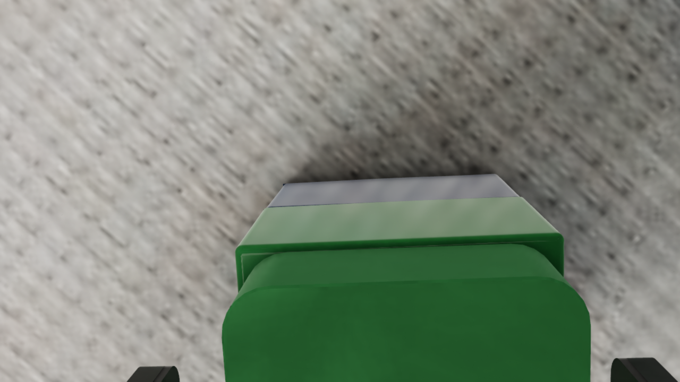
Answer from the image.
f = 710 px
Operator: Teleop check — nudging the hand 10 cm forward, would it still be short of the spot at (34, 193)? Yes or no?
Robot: no
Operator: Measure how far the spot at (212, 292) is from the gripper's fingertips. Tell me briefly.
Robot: 8.6 cm from the fingertips.
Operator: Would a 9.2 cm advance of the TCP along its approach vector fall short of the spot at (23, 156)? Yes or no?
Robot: no
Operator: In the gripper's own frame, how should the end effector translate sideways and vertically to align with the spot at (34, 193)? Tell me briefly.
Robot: Move 10.7 cm to the left and 3.0 cm up.
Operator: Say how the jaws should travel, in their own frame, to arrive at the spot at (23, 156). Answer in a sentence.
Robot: Go 10.9 cm to the left, 4.1 cm up and 6.7 cm forward.
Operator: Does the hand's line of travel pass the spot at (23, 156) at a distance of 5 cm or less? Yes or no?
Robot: no
